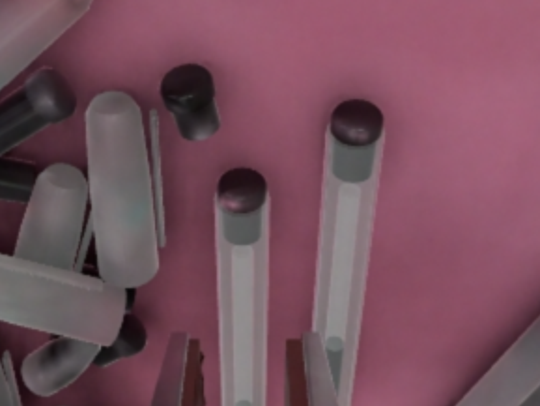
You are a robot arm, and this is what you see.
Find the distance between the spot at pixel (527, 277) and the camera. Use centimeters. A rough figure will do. About 19 cm.
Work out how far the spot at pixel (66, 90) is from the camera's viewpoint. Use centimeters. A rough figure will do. Close to 14 cm.
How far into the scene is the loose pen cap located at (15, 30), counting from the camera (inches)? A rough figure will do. Close to 5 in.
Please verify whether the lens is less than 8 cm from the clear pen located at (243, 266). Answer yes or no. no
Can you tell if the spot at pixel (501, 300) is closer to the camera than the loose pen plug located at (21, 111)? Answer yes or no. no
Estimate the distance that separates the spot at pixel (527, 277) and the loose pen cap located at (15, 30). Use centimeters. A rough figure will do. About 11 cm.
